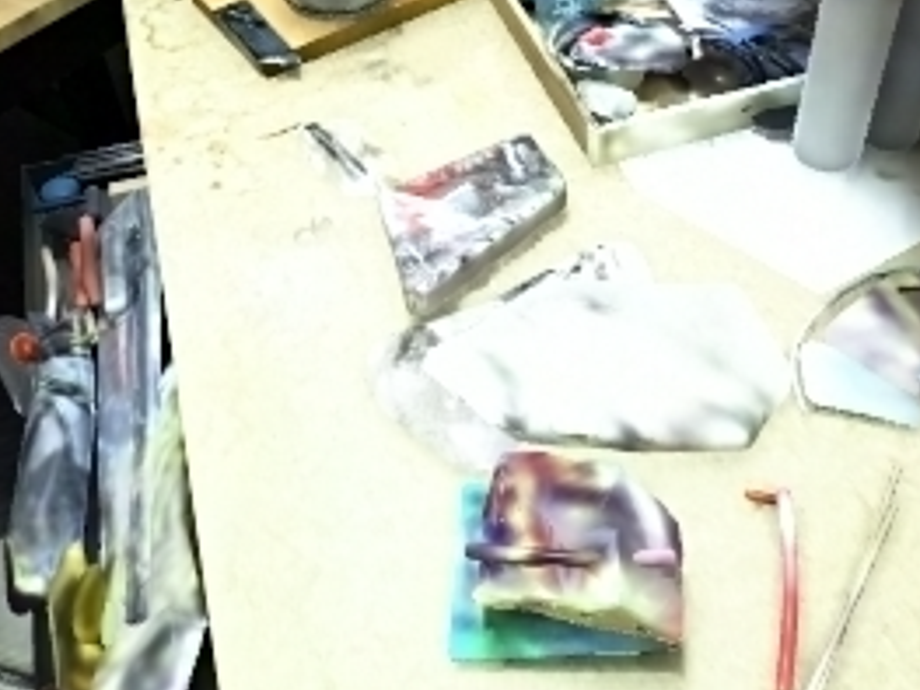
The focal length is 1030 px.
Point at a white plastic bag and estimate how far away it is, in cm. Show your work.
Pixel: (613, 397)
Endpoints: (424, 366), (789, 366)
Apparent size = 789 - 424 = 365 px
Real size ≈ 21.6 cm
Distance from the camera = focal length × real size / apparent size = 1030 × 21.6 / 365 = 61.0 cm
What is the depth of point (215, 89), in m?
0.835
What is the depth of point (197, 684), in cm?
72.1
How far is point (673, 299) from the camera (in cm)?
62.6
